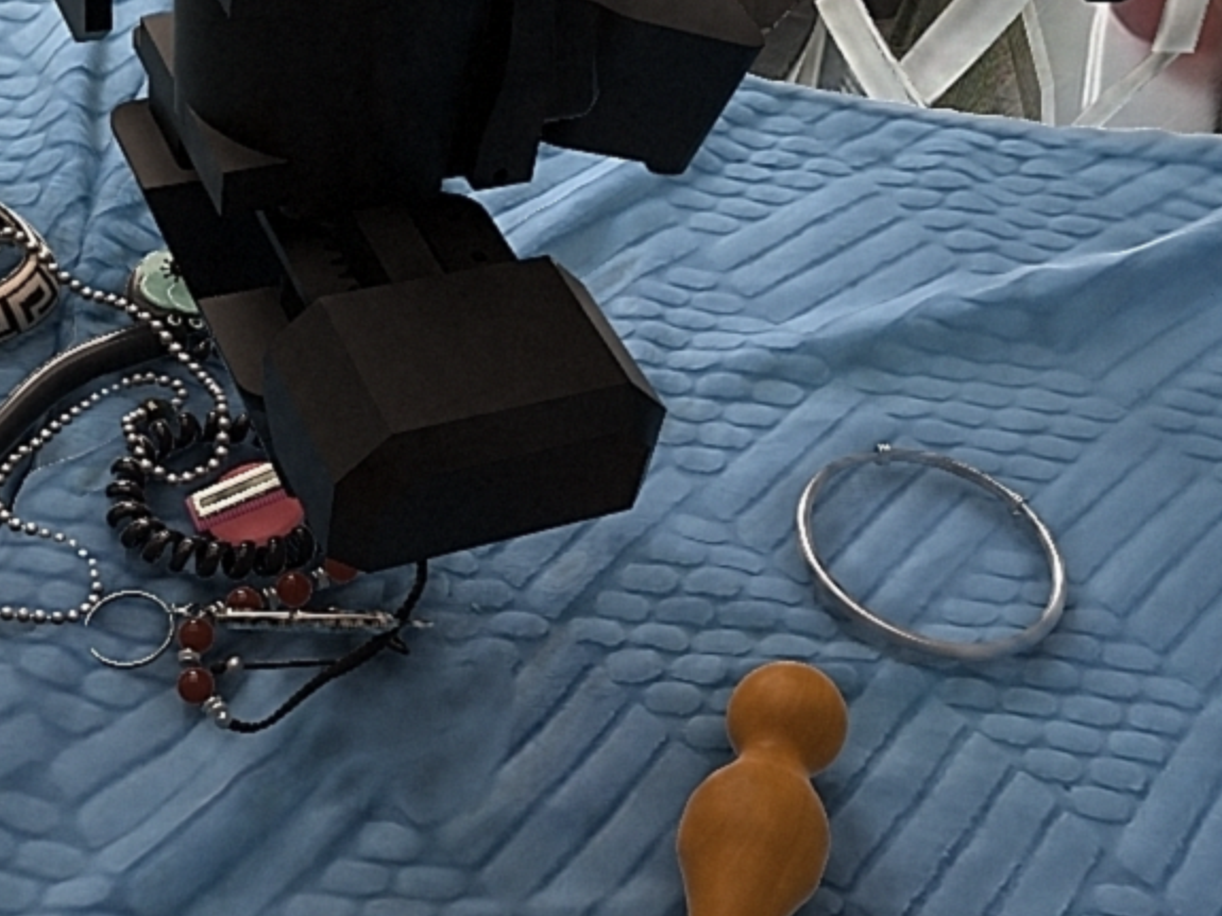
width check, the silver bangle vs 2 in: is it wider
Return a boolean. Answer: true
